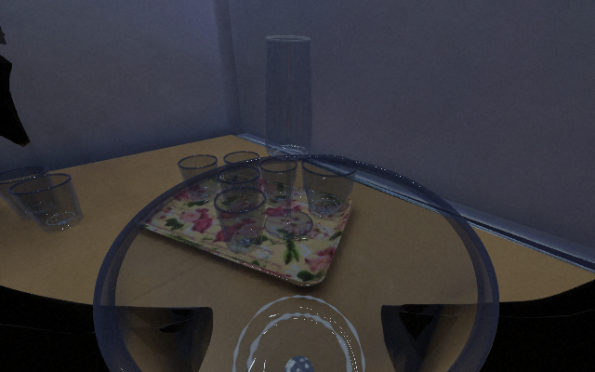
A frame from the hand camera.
I'd like the distance from the camera to the surface at 548,196. (Unit: millimeters) Answer in JSON.
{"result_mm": 348}
The surface at 33,88 is how far from the camera? (Unit: millimeters) Answer in JSON.
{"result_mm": 516}
From this vantage point, how far off is the tall clear glass @ 292,91? (Unit: millimeters) Answer in JSON.
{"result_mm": 248}
